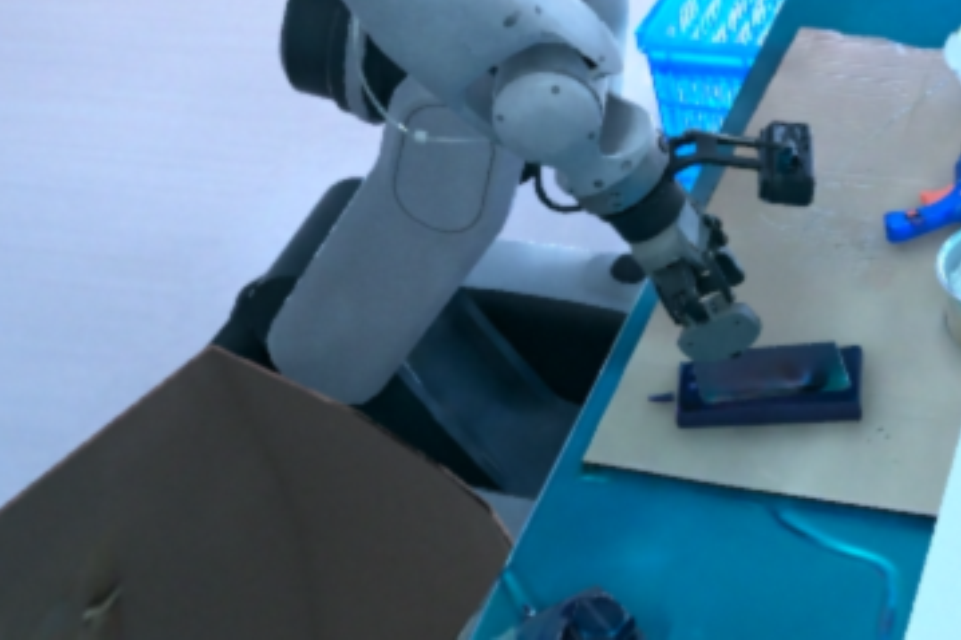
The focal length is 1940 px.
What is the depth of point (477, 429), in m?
2.211
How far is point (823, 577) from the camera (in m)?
1.435
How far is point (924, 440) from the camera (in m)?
1.526
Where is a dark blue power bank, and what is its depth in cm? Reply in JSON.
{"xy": [774, 413], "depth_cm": 154.7}
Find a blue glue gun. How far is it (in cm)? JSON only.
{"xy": [922, 220], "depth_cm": 171.8}
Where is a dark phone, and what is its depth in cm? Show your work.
Pixel: (809, 368)
Endpoints: (696, 378), (843, 364)
Apparent size = √((843 - 696)² + (378 - 364)²) = 148 px
Physical size ≈ 11.9 cm
Depth = focal length × physical size / apparent size = 1940 × 11.9 / 148 = 156.0 cm
